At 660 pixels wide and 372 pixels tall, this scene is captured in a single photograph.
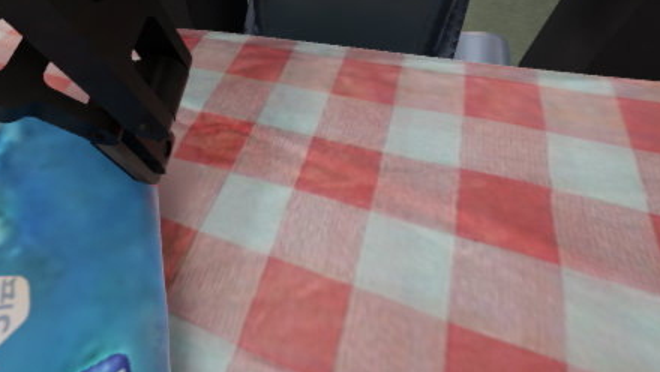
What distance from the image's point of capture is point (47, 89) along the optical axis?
0.064 m

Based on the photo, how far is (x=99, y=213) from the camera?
0.314ft

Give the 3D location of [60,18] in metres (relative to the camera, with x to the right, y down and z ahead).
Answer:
(-0.043, -0.026, 0.041)

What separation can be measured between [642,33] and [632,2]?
22mm

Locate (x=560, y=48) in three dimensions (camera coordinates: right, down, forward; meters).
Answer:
(0.192, -0.131, 0.358)

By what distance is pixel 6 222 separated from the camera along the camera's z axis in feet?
0.262

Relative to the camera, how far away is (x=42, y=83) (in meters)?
0.063

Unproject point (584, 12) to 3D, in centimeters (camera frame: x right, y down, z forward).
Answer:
(19.7, -15.1, 33.3)

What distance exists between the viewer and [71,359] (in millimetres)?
74

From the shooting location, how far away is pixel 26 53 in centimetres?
6.0

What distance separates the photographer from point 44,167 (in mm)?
92

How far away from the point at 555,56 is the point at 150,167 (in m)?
0.381

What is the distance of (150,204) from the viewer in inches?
4.45

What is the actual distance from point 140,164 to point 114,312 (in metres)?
0.048

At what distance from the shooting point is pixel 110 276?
0.291 feet
